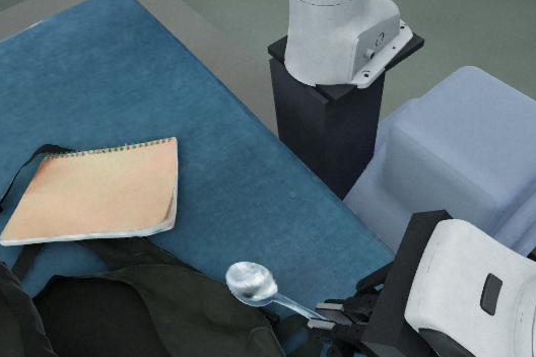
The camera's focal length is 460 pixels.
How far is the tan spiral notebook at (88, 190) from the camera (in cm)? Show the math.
True size ≈ 21.0 cm
Edge pixels: (23, 195), (177, 184)
Size in pixels = sqrt((177 - 23)^2 + (195 - 184)^2) = 154 px
Distance = focal length * true size / size in pixels = 460 * 21.0 / 154 = 62.7 cm
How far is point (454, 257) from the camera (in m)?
0.241
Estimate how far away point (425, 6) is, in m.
2.099
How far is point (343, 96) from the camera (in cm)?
70.6
